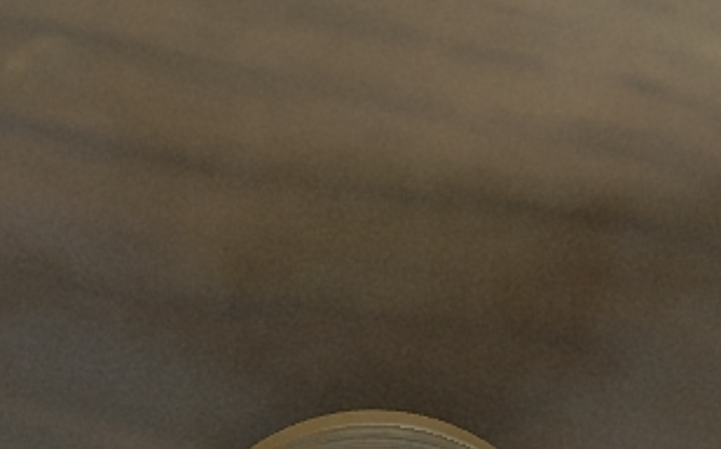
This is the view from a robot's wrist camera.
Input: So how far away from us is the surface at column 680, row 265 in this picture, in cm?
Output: ~17.6 centimetres
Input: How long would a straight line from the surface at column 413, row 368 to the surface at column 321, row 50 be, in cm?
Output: ~3.6 centimetres
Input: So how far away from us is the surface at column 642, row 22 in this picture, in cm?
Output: ~16.7 centimetres
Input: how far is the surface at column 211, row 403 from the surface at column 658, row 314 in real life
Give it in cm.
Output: ~4.8 centimetres
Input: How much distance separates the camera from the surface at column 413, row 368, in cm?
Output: ~18.0 centimetres
